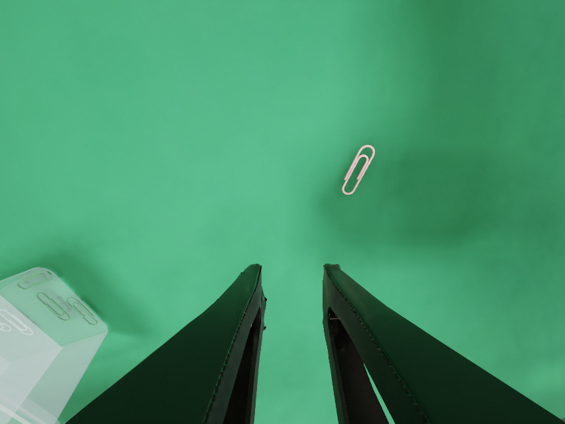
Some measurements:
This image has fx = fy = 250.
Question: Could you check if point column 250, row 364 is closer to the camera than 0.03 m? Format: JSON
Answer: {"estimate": false}

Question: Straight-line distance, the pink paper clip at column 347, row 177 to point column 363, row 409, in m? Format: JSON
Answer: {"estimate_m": 0.099}

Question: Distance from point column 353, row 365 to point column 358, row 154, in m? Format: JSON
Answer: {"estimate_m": 0.095}

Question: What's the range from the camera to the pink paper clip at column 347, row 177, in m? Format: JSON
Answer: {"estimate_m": 0.133}

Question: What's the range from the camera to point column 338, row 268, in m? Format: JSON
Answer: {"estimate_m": 0.079}

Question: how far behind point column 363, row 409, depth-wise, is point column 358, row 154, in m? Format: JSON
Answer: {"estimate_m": 0.067}

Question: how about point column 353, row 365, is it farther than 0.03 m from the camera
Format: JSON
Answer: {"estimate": true}

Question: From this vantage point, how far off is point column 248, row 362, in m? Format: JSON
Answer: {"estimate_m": 0.067}

